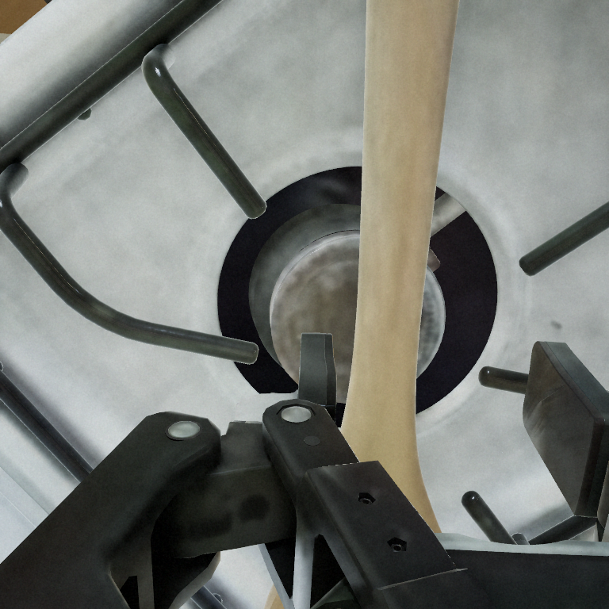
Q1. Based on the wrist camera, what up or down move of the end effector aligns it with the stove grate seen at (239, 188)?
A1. 3 centimetres up

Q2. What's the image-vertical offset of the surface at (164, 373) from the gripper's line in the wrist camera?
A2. 5 centimetres down

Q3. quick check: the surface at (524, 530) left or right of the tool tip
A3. Right

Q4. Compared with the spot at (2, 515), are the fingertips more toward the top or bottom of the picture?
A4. Top

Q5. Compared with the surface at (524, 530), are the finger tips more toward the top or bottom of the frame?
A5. Top

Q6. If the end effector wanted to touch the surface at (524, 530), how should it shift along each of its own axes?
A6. 6 centimetres right, 11 centimetres down, 8 centimetres forward

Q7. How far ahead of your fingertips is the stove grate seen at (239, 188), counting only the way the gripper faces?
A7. Approximately 4 centimetres

